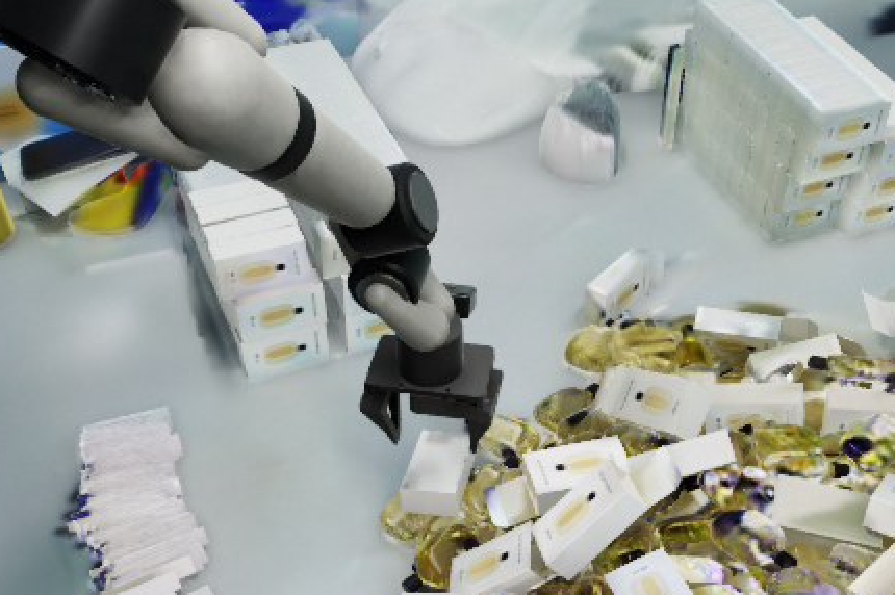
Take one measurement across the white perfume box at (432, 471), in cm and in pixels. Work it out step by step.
Physical span ~ 5.7 cm
Edges: (408, 464), (466, 482)
Apparent span = sqrt((466 - 408)**2 + (482 - 464)**2) = 61 px
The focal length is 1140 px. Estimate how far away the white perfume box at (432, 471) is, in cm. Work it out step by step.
Depth = focal length * physical span / apparent span = 1140 * 5.7 / 61 = 106.5 cm
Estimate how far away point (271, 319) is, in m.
1.162
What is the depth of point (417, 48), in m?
1.567
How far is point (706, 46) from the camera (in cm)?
142.9
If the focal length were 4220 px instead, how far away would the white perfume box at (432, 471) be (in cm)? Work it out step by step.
Depth = focal length * physical span / apparent span = 4220 * 5.7 / 61 = 394.3 cm
